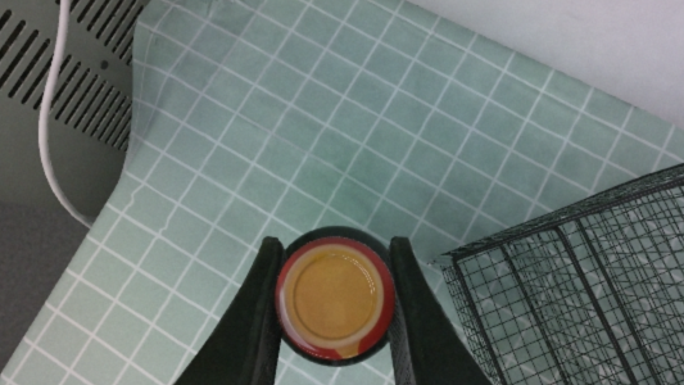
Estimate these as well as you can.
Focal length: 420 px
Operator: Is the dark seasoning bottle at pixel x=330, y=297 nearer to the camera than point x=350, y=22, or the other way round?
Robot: dark seasoning bottle at pixel x=330, y=297
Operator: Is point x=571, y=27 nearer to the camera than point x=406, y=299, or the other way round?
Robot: point x=406, y=299
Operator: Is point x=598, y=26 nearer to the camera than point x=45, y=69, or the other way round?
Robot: point x=598, y=26
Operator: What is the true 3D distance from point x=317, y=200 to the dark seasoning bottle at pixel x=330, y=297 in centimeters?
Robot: 34
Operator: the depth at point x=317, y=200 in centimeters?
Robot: 45
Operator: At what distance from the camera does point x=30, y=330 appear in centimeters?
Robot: 43
